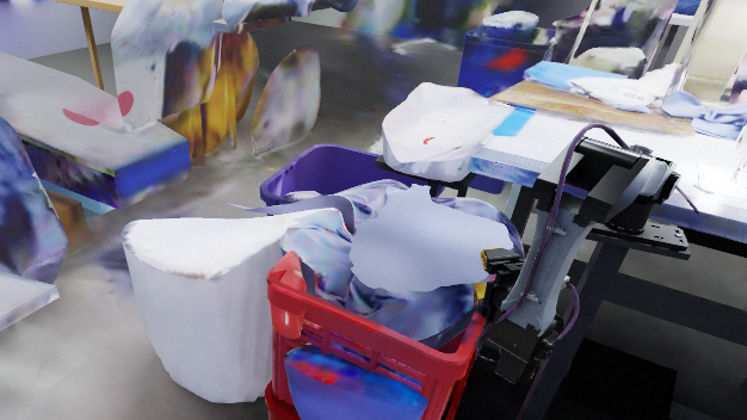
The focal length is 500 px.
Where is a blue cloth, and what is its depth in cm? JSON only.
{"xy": [550, 70], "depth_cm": 172.9}
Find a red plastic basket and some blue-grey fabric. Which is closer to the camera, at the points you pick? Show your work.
Red plastic basket: pixel (437, 370), depth ≈ 80.0 cm
Blue-grey fabric: pixel (395, 255), depth ≈ 96.8 cm
Compare the depths: 80.0 < 96.8
Closer to the camera: red plastic basket
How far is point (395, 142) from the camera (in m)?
1.294
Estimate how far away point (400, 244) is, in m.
1.003
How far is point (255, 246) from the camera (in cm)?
115.1
